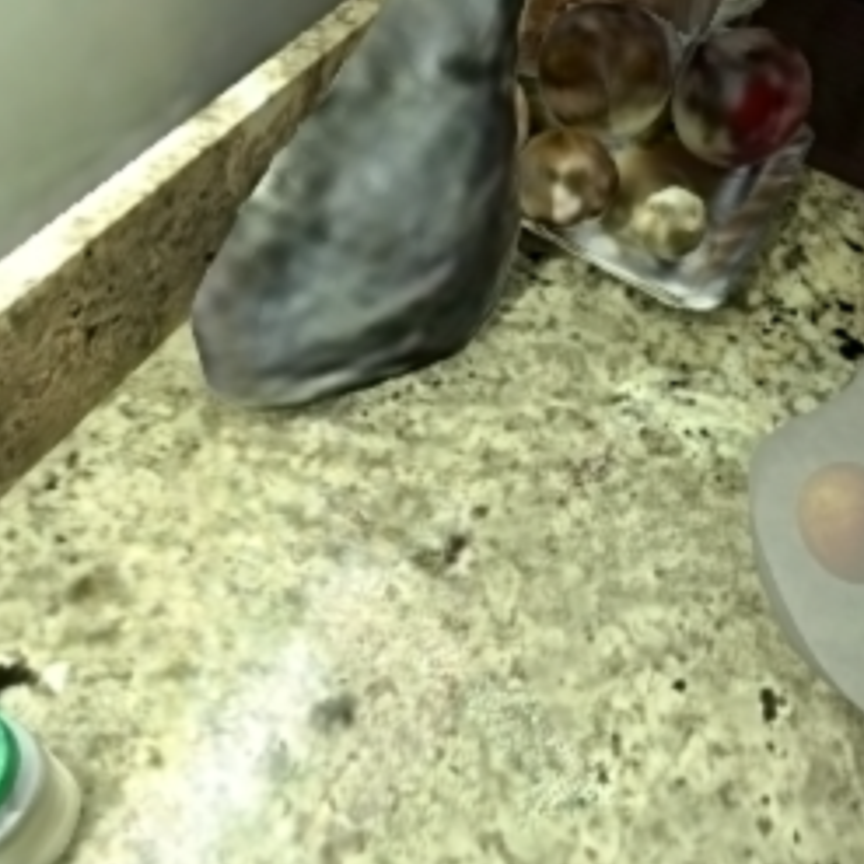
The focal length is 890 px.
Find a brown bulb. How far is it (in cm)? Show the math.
Location: (550, 169)
Edges: (565, 129), (573, 230)
Apparent size = √((573 − 565)² + (230 − 129)²) = 101 px
Physical size ≈ 6.4 cm
Depth = focal length × physical size / apparent size = 890 × 6.4 / 101 = 56.4 cm
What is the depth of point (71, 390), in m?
0.448
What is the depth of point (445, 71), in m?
0.432
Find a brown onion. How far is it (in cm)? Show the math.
Location: (599, 85)
Edges: (539, 73), (674, 73)
Apparent size = 674 − 539 = 135 px
Physical size ≈ 9.6 cm
Depth = focal length × physical size / apparent size = 890 × 9.6 / 135 = 63.3 cm
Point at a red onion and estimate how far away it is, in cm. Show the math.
Location: (729, 82)
Edges: (741, 27), (741, 167)
Apparent size = 167 − 27 = 140 px
Physical size ≈ 9.6 cm
Depth = focal length × physical size / apparent size = 890 × 9.6 / 140 = 61.0 cm
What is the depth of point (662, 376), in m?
0.562
